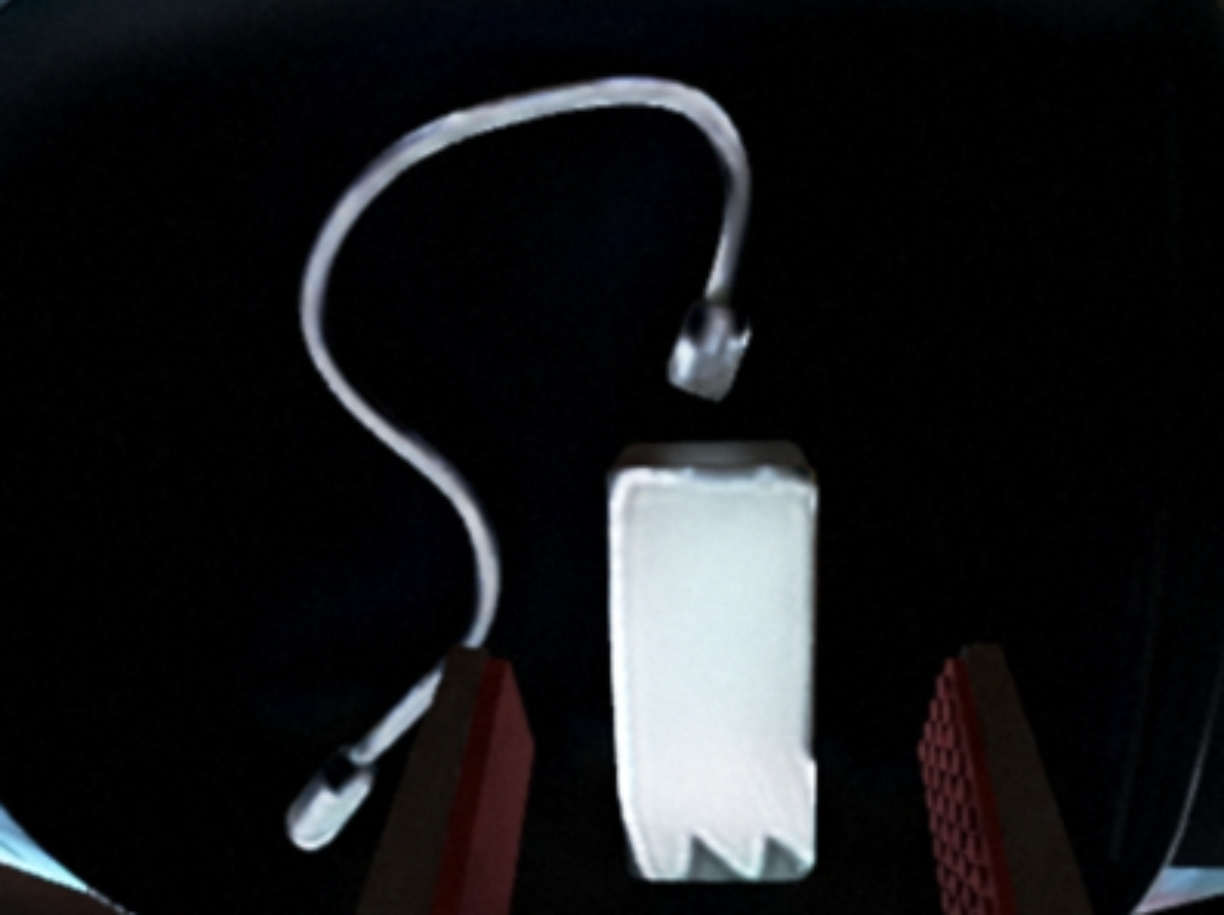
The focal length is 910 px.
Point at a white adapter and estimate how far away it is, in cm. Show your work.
Pixel: (729, 768)
Opposite edges: (613, 660), (813, 660)
Span in the image = 813 - 613 = 200 px
Real span ≈ 3.1 cm
Distance = focal length × real span / span in the image = 910 × 3.1 / 200 = 14.1 cm
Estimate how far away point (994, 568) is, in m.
0.151
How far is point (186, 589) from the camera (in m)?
0.162
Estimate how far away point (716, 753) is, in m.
0.135
